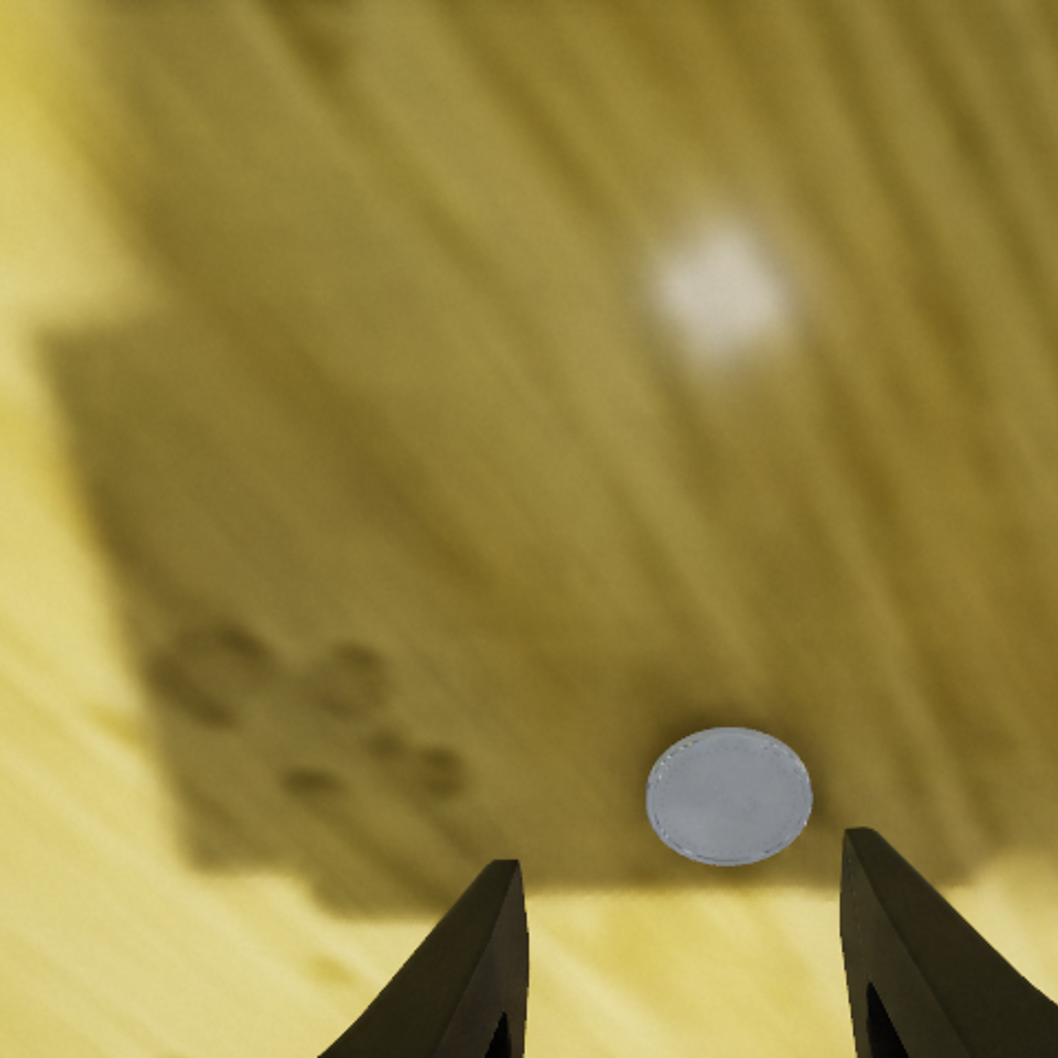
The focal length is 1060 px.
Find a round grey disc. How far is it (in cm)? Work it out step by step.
Position in the image: (741, 807)
Edges: (645, 796), (812, 796)
Span in the image = 812 - 645 = 167 px
Actual span ~ 2.0 cm
Distance from the camera = focal length * actual span / span in the image = 1060 * 2.0 / 167 = 12.7 cm
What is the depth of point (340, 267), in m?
0.10
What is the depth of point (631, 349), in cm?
10.3
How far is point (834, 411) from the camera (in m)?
0.11
